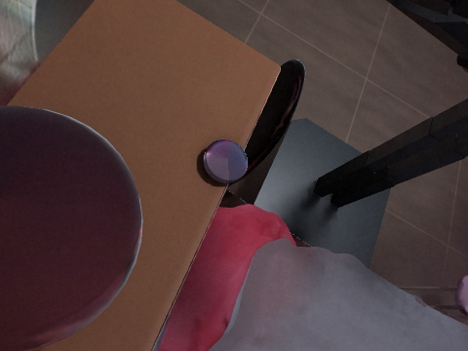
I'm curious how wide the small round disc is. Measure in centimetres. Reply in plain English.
To fit around the small round disc, the fingers should spread 5.4 cm.

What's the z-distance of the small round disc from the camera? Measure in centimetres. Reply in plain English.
The camera is separated from the small round disc by 43.4 cm.

